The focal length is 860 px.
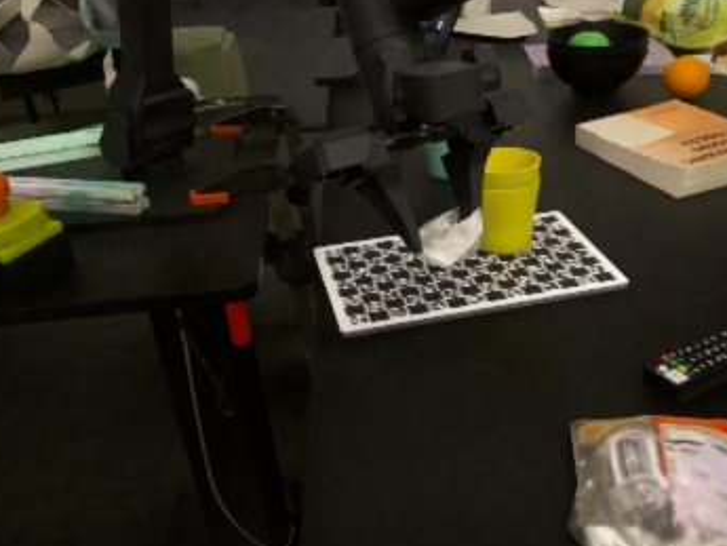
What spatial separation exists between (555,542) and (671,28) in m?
1.42

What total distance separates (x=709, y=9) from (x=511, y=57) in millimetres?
396

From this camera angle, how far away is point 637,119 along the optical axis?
1250 millimetres

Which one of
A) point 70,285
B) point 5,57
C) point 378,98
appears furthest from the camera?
point 5,57

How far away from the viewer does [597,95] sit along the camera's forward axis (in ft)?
4.86

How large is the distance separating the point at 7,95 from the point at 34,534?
945 mm

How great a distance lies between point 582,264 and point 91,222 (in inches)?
19.85

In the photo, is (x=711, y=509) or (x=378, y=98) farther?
(x=378, y=98)

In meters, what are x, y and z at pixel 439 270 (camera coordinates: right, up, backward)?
(0.083, 0.002, -0.932)

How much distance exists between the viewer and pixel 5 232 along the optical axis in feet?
2.54

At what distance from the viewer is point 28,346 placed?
241.9 centimetres

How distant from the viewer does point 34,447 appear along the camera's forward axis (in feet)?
6.57

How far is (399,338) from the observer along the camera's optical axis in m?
0.83

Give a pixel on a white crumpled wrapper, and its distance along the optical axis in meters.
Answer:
[441, 245], 0.676 meters

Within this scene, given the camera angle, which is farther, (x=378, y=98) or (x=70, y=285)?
(x=70, y=285)

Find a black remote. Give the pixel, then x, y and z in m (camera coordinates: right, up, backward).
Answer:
[664,378], at (0.249, -0.086, -0.687)

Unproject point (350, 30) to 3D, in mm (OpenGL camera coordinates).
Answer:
(-7, 178, -668)

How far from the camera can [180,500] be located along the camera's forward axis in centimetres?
177.9

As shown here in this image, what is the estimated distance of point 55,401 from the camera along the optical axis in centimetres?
216.4
